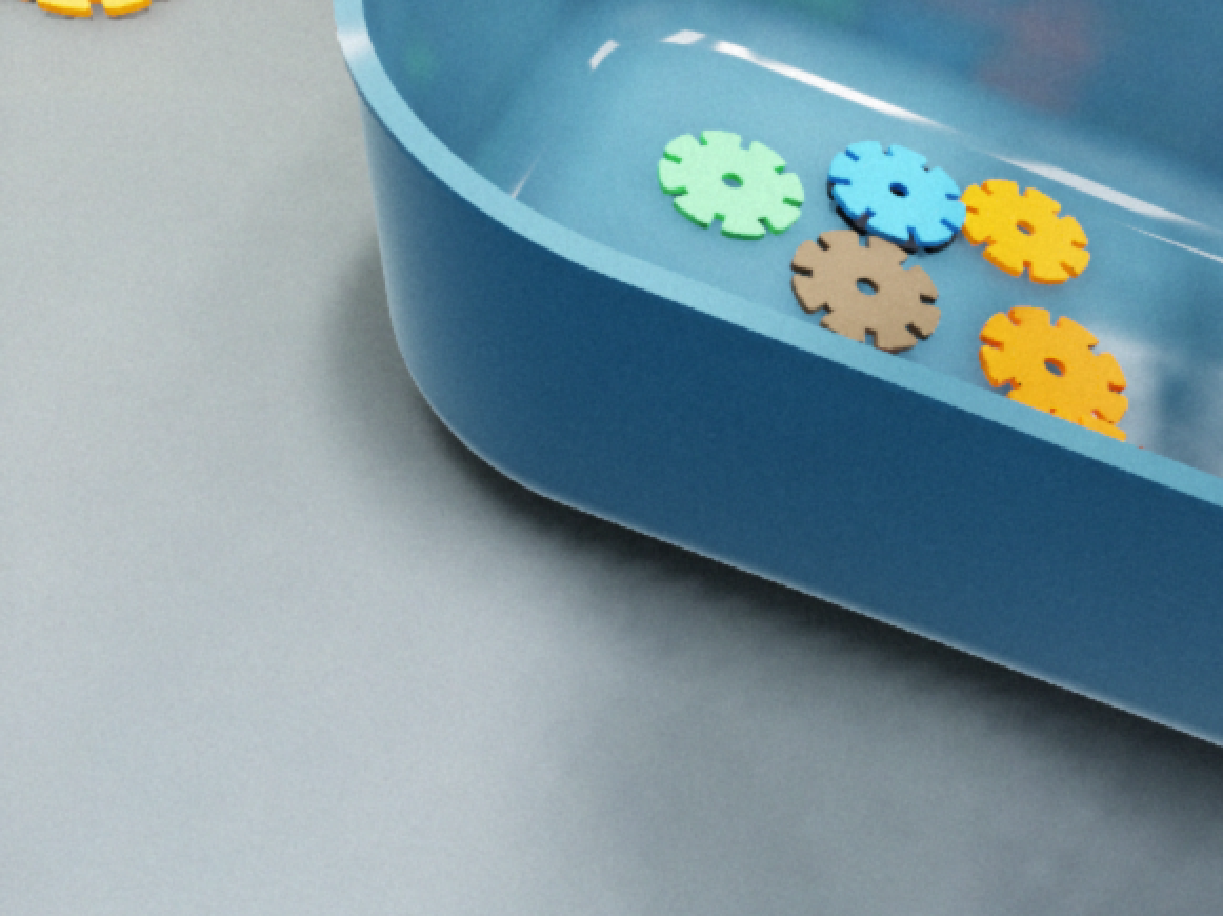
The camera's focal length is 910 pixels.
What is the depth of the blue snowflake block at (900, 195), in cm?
20.1
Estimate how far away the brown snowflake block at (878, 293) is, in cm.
18.2
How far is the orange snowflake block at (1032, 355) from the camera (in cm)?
18.4
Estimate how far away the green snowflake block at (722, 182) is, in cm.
19.2
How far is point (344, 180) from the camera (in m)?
0.174
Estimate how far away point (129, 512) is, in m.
0.128
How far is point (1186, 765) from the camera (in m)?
0.145
